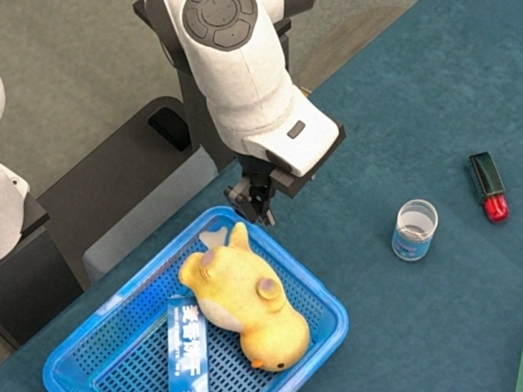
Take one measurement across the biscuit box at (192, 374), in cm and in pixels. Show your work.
Real size ≈ 5.5 cm
Edge pixels: (168, 376), (209, 374)
Size in the image = sqrt((209 - 168)^2 + (376 - 374)^2) = 41 px
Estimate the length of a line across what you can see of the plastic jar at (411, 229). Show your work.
Real size ≈ 5.4 cm
Edge pixels: (396, 224), (432, 236)
Size in the image = sqrt((432 - 396)^2 + (236 - 224)^2) = 38 px
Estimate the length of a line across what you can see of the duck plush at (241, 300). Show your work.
Real size ≈ 21.9 cm
Edge pixels: (199, 234), (286, 368)
Size in the image = sqrt((286 - 199)^2 + (368 - 234)^2) = 160 px
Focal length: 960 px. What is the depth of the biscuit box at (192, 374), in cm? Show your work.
Depth = focal length * real size / size in the image = 960 * 5.5 / 41 = 128.8 cm
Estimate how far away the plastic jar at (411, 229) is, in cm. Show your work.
Depth = focal length * real size / size in the image = 960 * 5.4 / 38 = 136.4 cm
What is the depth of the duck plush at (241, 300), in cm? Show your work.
Depth = focal length * real size / size in the image = 960 * 21.9 / 160 = 131.4 cm
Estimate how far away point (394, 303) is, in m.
1.396
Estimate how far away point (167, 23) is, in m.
0.914
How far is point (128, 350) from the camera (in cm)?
135.5
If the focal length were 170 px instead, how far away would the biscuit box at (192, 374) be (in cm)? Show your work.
Depth = focal length * real size / size in the image = 170 * 5.5 / 41 = 22.8 cm
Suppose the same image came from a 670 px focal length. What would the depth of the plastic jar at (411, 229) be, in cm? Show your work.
Depth = focal length * real size / size in the image = 670 * 5.4 / 38 = 95.2 cm
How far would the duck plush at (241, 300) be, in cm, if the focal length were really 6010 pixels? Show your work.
Depth = focal length * real size / size in the image = 6010 * 21.9 / 160 = 822.6 cm
